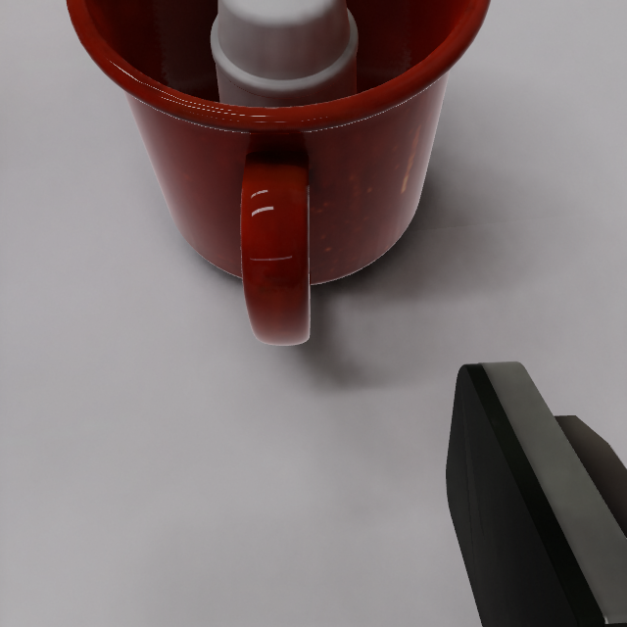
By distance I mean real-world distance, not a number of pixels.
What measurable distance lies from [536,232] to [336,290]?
0.066 meters

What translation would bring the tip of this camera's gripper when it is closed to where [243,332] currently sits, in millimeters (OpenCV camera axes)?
(-6, -5, 106)

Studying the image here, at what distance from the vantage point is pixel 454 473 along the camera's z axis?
0.079 m

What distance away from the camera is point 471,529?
0.071 meters

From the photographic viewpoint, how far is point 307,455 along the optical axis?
0.175 metres

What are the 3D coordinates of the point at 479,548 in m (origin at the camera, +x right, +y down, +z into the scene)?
(0.017, 0.024, 0.068)

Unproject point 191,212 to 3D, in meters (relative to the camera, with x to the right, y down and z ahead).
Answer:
(-0.032, -0.026, 0.168)

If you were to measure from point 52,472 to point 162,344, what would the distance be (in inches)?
1.77

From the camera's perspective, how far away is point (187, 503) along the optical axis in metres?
0.170

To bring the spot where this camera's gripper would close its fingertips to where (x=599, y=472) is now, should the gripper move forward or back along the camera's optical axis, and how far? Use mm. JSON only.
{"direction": "back", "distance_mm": 21}

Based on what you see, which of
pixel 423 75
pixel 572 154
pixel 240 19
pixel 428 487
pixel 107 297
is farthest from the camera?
pixel 572 154

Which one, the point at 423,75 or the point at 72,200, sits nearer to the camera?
the point at 423,75

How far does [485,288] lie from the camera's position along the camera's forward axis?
0.195 m

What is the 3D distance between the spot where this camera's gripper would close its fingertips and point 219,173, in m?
0.073

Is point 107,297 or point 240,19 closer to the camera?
point 240,19

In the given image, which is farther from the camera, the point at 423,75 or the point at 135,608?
the point at 135,608

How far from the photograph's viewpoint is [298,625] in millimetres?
157

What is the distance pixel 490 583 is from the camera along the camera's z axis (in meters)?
0.064

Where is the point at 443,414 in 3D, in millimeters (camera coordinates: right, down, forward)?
(36, 28, 179)

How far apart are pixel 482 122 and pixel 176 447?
14.6cm

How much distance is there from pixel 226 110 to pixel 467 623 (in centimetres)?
13.0

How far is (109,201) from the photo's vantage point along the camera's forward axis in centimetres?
20.9

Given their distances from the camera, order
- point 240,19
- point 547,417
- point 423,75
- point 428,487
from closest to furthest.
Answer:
point 547,417 < point 423,75 < point 240,19 < point 428,487

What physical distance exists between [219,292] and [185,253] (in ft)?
0.058

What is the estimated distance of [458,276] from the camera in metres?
0.197

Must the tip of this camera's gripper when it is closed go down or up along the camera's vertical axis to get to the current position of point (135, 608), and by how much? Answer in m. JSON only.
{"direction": "down", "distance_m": 0.062}

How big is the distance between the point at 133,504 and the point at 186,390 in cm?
3.3
